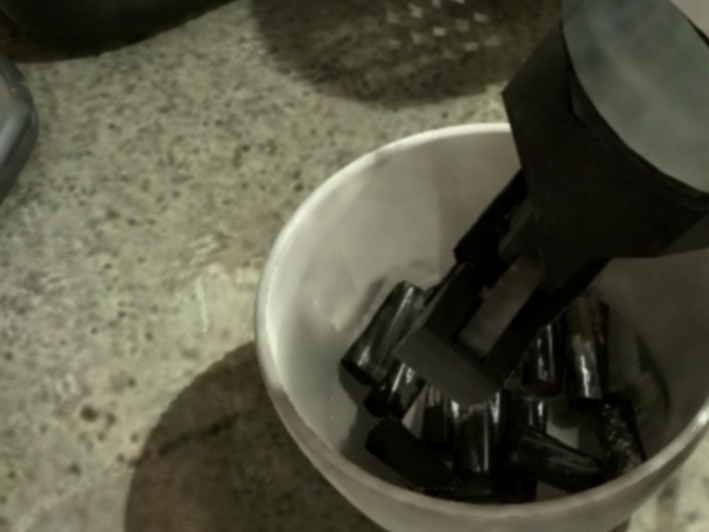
**Checking: how far is the spot at column 166, row 431 from my camera right now?**
About 70.2 cm

**How much more distant than the spot at column 397, row 499 is the spot at column 94, row 376?**
About 12.8 cm

**Depth to the spot at column 12, row 204, please.**
About 76.7 cm

**Looking at this photo, what's the depth of the spot at column 690, row 87?**
About 41.9 cm

